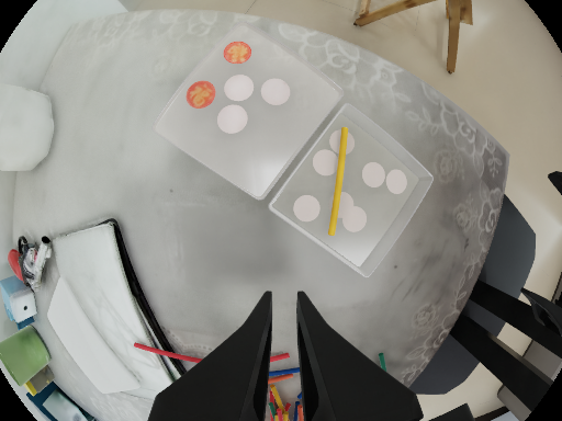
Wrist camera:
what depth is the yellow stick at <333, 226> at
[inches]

about 5.7 inches

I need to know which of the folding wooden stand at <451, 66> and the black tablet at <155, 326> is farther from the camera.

the folding wooden stand

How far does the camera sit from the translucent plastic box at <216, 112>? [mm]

about 127 millimeters

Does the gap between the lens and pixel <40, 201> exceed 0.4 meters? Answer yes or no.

no

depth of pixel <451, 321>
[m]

about 0.158 meters

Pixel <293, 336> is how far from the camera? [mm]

about 161 millimeters

